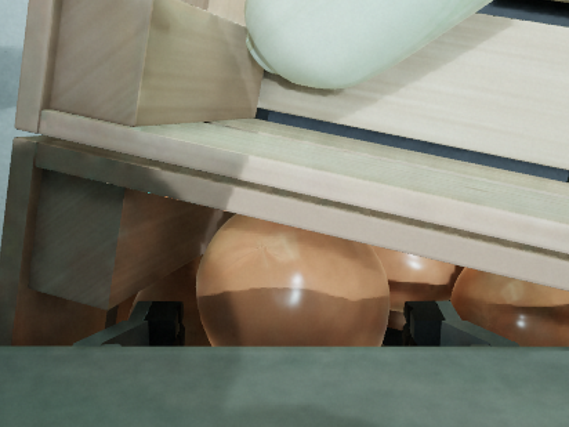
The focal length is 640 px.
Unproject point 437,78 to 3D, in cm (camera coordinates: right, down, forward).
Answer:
(6.4, -5.7, 26.7)

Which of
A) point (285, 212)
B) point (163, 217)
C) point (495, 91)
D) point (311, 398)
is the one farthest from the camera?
point (495, 91)

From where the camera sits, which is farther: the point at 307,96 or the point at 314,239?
the point at 307,96

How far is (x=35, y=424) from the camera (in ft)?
0.436

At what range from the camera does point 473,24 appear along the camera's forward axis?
261mm

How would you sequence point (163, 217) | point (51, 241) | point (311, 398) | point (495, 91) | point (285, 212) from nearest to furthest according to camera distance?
point (311, 398) → point (285, 212) → point (51, 241) → point (163, 217) → point (495, 91)

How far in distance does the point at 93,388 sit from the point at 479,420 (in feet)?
0.275

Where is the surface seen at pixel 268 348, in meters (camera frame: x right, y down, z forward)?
(-0.004, 0.034, 0.163)

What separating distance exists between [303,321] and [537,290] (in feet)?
0.268

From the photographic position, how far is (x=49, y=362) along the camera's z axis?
6.12 inches

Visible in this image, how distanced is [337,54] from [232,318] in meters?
0.096

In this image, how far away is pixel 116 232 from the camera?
0.179 meters

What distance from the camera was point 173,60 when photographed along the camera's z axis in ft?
0.616

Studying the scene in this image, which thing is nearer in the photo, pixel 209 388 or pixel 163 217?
pixel 209 388

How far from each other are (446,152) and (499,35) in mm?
61

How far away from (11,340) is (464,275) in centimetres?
14.9

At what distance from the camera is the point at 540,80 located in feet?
0.848

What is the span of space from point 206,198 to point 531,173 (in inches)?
7.21

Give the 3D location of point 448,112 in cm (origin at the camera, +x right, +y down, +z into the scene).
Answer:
(6.9, -4.3, 26.9)

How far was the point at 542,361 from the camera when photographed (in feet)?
0.509

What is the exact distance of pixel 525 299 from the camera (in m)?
0.207

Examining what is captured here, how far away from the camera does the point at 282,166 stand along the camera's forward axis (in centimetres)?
16.1

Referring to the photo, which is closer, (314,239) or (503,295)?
(314,239)
